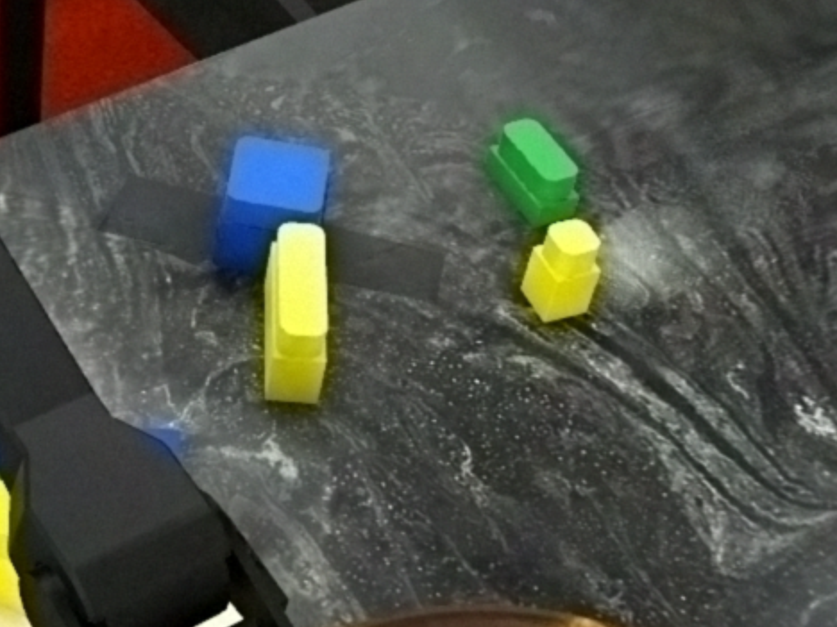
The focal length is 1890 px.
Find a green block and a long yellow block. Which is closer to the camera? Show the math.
Green block: at (524, 161), depth ≈ 124.0 cm
Long yellow block: at (299, 365), depth ≈ 110.0 cm
Depths: 110.0 < 124.0
Closer to the camera: long yellow block
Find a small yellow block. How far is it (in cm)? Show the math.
Location: (555, 290)
Edge pixels: (546, 321), (580, 219)
Span in the image = sqrt((580 - 546)^2 + (321 - 219)^2) = 108 px
Actual span ≈ 6.7 cm
Distance from the camera = focal length * actual span / span in the image = 1890 * 6.7 / 108 = 117.2 cm
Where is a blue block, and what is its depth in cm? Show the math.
Location: (269, 179)
Edge pixels: (262, 273), (283, 143)
Span in the image = sqrt((283 - 262)^2 + (273 - 143)^2) = 132 px
Actual span ≈ 8.3 cm
Distance from the camera = focal length * actual span / span in the image = 1890 * 8.3 / 132 = 118.8 cm
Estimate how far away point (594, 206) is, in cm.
126.7
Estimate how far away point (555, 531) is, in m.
1.073
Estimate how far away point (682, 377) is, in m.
1.165
